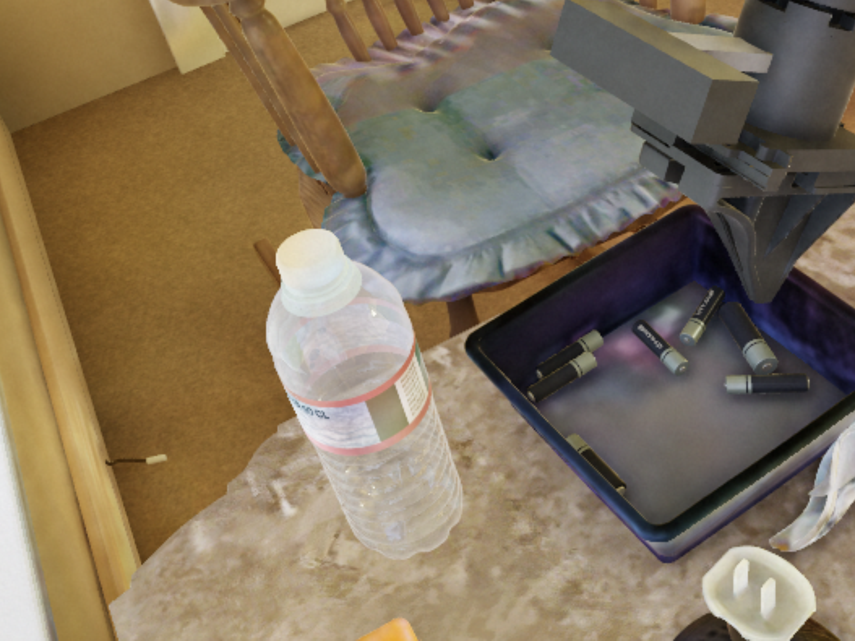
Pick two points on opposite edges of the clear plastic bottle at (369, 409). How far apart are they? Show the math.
Physical span ~ 6.2 cm
Edge pixels: (307, 436), (431, 384)
Span in pixels = sqrt((431 - 307)**2 + (436 - 384)**2) = 134 px
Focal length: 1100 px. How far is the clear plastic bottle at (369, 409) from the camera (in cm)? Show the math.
Distance = focal length * physical span / span in pixels = 1100 * 6.2 / 134 = 50.9 cm
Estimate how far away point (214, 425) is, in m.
1.454
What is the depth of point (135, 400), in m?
1.516
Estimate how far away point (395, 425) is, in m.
0.499
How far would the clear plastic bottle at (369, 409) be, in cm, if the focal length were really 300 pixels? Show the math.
Distance = focal length * physical span / span in pixels = 300 * 6.2 / 134 = 13.9 cm
